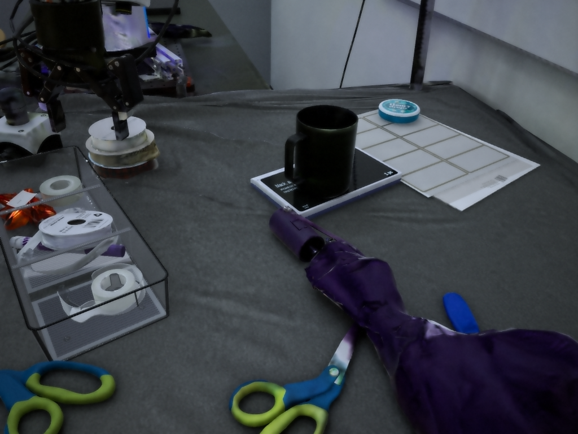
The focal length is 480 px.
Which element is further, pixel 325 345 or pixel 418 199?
pixel 418 199

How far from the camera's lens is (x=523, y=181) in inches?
29.31

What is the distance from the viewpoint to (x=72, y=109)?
888 millimetres

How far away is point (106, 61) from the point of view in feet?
1.88

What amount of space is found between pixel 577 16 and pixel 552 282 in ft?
1.53

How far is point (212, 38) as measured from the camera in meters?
1.36

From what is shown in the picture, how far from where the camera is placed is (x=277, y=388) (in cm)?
42.3

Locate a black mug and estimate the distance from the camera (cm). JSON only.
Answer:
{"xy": [325, 142], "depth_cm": 60.6}

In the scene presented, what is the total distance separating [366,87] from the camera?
1.08 metres

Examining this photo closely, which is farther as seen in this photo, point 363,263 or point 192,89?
point 192,89

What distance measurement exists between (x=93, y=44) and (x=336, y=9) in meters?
1.33

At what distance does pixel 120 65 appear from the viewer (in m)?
0.56

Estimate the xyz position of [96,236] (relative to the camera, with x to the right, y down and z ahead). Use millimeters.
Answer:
(-224, 23, 561)

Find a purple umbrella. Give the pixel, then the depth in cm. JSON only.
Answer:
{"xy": [476, 377], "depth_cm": 36.5}

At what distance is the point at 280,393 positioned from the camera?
1.373 ft

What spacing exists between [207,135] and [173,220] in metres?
0.24

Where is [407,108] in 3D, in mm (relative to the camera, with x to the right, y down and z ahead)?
(224, -205, 911)

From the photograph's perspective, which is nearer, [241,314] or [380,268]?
[380,268]

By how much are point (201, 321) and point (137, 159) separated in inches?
12.42
